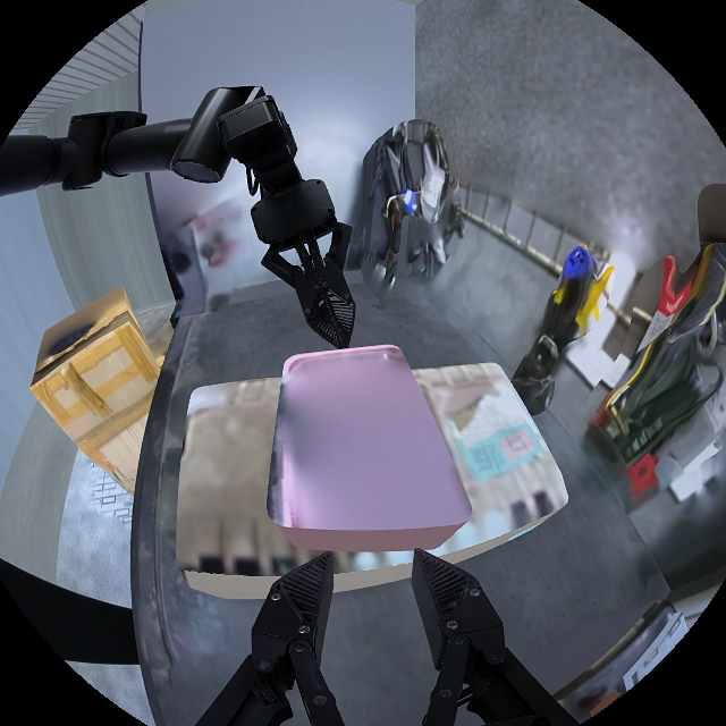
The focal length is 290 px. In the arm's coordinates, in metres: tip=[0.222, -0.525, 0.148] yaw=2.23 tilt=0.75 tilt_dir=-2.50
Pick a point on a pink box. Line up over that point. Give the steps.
Pink box: at (422, 541)
Going straight down, the gripper lands at: (369, 577)
Gap right in the image ≈ 0.035 m
Gap up in the image ≈ 0.019 m
Image right, in the arm's axes = (cos(yaw), sin(yaw)) = (cos(2.23), sin(2.23)) = (-0.612, 0.790)
Image up, in the arm's axes = (-sin(yaw), cos(yaw)) = (-0.790, -0.612)
Move = gap right * image right + gap up * image up = 0.035 * (-0.612, 0.790) + 0.019 * (-0.790, -0.612) = (-0.036, 0.016) m
New position = tip + move = (0.222, -0.525) + (-0.036, 0.016) = (0.186, -0.509) m
Length of the move = sqrt((-0.036)^2 + 0.016^2) = 0.039 m
Lined up before moving (within 0.02 m)? 0.039 >= 0.02, so no
